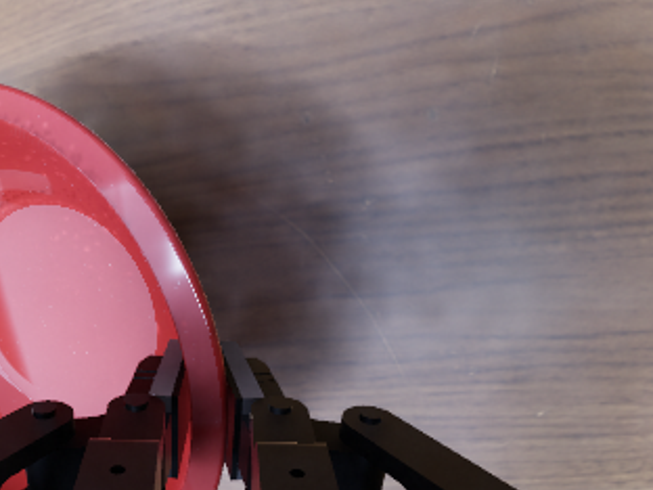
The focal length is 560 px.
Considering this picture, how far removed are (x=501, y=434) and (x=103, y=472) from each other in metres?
0.17

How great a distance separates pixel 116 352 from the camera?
0.596ft

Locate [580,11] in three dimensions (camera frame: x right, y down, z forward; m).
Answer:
(0.094, -0.085, 0.178)

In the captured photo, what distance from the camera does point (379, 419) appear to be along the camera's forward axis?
110 millimetres

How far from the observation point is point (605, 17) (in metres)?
0.18

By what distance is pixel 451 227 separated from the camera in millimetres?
199

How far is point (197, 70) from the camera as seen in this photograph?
0.20 meters

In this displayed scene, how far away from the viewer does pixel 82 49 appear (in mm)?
212

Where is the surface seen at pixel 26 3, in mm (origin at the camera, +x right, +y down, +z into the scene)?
(-128, -115, 212)

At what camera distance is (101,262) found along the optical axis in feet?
0.58

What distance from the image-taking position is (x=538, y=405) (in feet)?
0.67

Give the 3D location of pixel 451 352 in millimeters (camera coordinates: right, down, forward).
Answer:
(48, 39, 206)

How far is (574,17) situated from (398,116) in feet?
0.25

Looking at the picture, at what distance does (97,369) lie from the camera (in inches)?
7.26

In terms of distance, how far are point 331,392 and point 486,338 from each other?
0.212 feet
